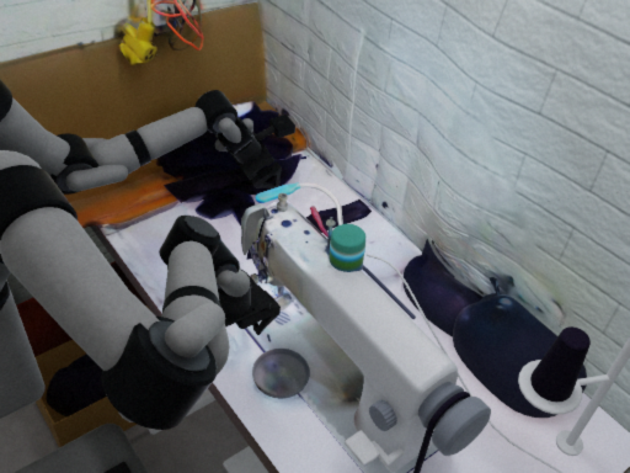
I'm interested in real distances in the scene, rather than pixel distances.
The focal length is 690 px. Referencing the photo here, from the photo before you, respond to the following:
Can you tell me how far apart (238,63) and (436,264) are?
711 millimetres

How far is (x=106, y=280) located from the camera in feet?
2.10

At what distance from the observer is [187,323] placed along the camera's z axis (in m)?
0.62

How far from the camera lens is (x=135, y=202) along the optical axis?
4.865 ft

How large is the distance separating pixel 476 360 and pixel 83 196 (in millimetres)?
883

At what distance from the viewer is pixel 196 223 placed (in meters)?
0.88

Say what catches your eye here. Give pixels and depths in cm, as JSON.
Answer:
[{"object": "small grey dish", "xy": [286, 376], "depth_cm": 119.1}, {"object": "handwheel", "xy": [450, 426], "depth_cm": 92.4}, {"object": "thread stand", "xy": [566, 441], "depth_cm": 112.9}, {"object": "yellow power socket", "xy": [135, 46], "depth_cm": 141.6}]

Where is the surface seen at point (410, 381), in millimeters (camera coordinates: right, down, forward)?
(131, 199, 952)

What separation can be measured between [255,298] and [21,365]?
0.34m

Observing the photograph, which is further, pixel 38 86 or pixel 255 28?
pixel 255 28

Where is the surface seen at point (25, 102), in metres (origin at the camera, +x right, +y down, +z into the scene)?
(-0.589, -0.271, 1.403)

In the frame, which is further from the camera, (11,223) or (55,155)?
(55,155)

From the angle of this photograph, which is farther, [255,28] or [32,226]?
[255,28]

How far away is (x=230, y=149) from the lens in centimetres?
130.9

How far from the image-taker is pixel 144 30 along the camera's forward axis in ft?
4.60

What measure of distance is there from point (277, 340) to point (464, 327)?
0.33 metres

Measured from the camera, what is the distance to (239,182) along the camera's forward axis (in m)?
1.47

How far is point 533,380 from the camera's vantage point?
969mm
